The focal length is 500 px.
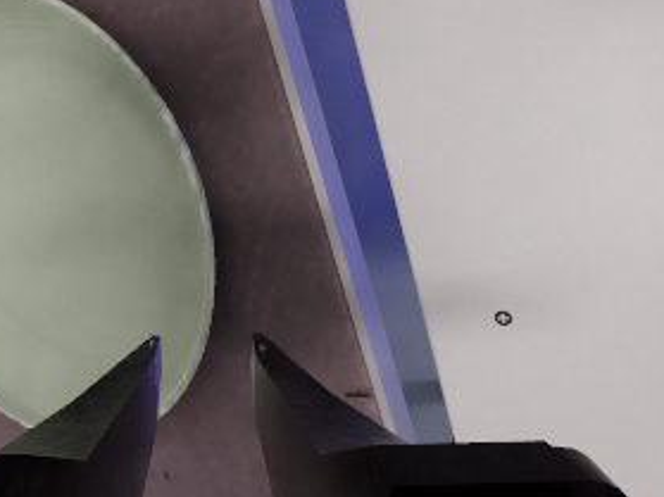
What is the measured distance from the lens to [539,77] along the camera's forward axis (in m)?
0.149

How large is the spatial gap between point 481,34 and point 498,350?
3.87 inches

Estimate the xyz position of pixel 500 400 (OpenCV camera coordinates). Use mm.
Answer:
(51, 48, 184)

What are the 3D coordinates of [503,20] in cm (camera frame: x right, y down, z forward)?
(4.4, -6.5, 14.7)

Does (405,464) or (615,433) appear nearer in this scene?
(405,464)

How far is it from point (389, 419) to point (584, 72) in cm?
13.2

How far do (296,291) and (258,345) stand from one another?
68mm

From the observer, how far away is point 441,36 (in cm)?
15.1

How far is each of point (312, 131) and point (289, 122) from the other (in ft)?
0.033

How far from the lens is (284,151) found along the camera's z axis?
0.174 m

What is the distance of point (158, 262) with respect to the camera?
0.656 feet

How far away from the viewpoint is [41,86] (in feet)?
0.616

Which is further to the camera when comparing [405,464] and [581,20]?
[581,20]

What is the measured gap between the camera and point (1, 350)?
0.773ft

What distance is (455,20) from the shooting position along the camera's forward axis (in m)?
0.149

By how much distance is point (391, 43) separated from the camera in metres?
0.155
